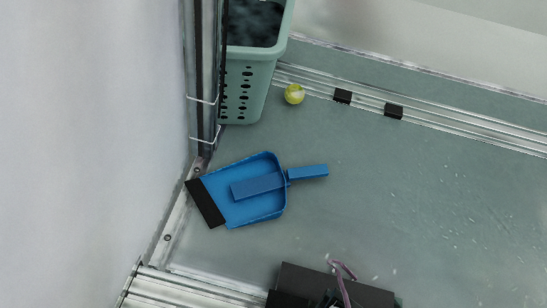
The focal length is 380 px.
Depth-wise, of the spot at (346, 108) and the blue dustpan at (211, 198), the nearer is the blue dustpan at (211, 198).
Comparing how far the spot at (464, 295) and the yellow ball at (295, 93) are from the camera, the farther is the yellow ball at (295, 93).
The range from the camera to the spot at (369, 120) is 82.9 cm.
